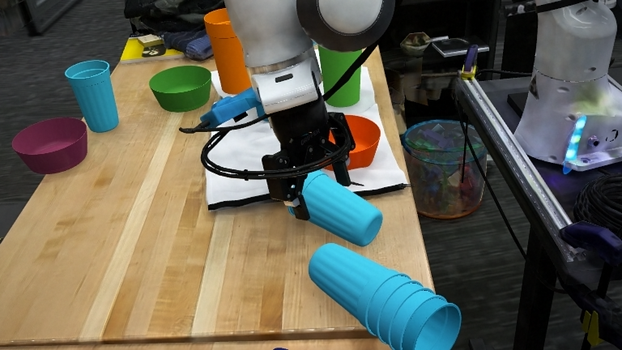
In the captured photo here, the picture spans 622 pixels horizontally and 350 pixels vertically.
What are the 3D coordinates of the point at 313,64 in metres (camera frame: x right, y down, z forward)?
(0.003, -0.131, 0.699)

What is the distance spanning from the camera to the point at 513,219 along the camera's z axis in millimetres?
2382

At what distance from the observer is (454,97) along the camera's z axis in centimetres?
126.0

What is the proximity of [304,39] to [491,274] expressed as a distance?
1.666 meters

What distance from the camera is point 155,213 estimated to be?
86.8 cm

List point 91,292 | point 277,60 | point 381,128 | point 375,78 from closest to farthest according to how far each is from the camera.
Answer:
1. point 277,60
2. point 91,292
3. point 381,128
4. point 375,78

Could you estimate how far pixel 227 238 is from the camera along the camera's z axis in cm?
81.1

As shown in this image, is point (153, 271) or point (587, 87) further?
point (587, 87)

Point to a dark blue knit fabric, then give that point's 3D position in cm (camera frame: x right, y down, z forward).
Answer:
(198, 45), at (-24.9, -28.5, 129.7)

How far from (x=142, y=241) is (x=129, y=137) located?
0.995ft

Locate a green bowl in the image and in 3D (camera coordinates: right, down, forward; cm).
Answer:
[191, 91], at (-22.2, -15.5, 109.1)

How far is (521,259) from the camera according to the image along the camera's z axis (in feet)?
7.169

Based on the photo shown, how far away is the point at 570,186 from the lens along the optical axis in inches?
36.97

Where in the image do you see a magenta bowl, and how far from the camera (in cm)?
[44,138], 103.3 cm

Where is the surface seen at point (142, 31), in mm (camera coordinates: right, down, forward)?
(-410, -349, 1426)

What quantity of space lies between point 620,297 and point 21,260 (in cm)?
190.5

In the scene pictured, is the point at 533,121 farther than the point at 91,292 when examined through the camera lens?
Yes

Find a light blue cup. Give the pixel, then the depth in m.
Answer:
(398, 298), 0.605 m

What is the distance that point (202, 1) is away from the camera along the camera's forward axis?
1412 mm

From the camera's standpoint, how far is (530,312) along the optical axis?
1220mm

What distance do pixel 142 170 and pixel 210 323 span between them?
14.45 inches
